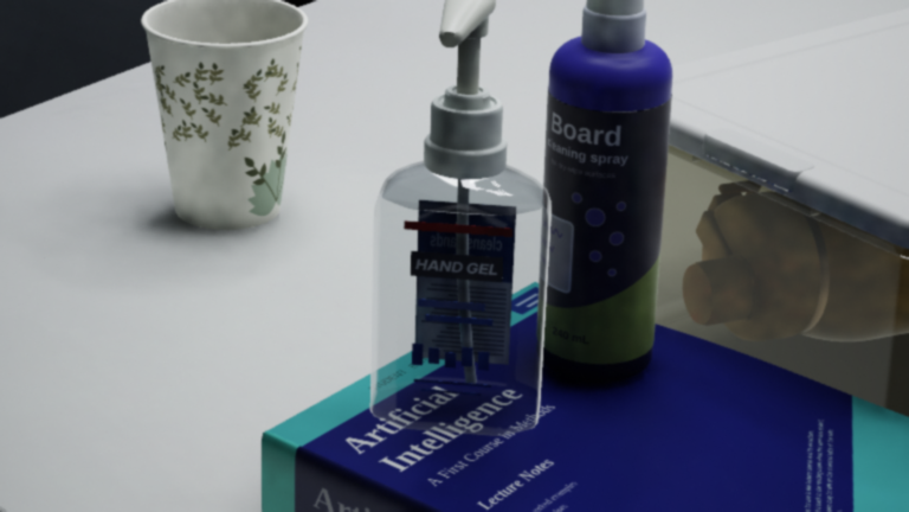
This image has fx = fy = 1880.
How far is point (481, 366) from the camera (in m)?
0.728
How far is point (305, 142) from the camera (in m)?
1.138
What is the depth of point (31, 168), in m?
1.086
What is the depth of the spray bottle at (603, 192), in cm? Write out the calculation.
Real size ~ 14.0 cm
Opposite edges: (594, 382), (611, 53)
Apparent size = sqrt((611 - 594)**2 + (382 - 53)**2) = 329 px
Depth = focal length * real size / apparent size = 1880 * 14.0 / 329 = 80.0 cm
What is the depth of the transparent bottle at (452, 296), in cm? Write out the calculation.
Real size ~ 6.7 cm
Opposite edges: (371, 292), (545, 302)
Apparent size = sqrt((545 - 371)**2 + (302 - 292)**2) = 174 px
Depth = focal length * real size / apparent size = 1880 * 6.7 / 174 = 72.4 cm
